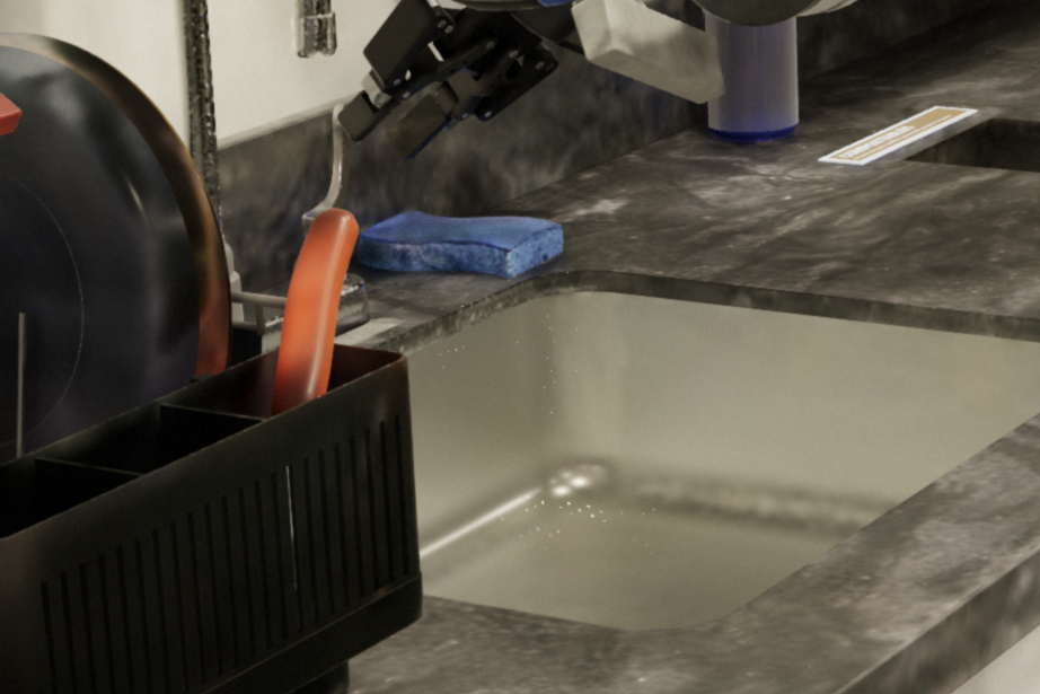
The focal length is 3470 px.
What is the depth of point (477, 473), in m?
2.07
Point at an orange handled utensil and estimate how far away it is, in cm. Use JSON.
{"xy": [314, 333], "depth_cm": 138.4}
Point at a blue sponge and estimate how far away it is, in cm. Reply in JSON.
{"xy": [413, 246], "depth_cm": 212.2}
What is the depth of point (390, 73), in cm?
200.2
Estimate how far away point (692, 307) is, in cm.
208.7
